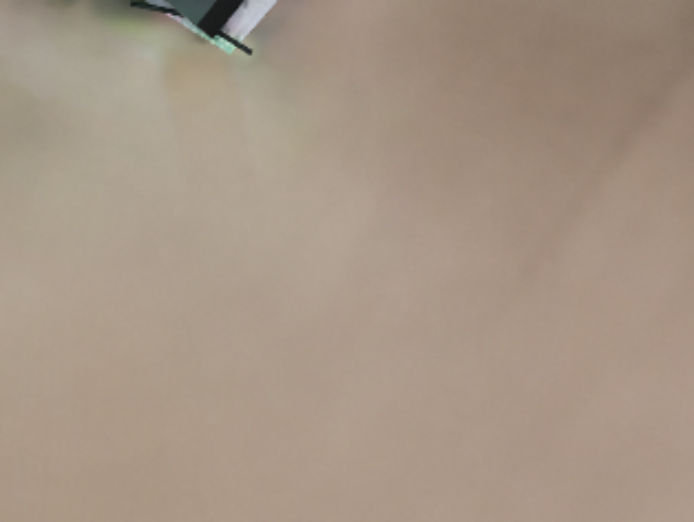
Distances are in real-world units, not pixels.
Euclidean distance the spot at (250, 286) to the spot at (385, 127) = 10.9 cm
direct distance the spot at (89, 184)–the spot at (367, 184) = 16.8 cm
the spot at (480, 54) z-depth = 71.6 cm
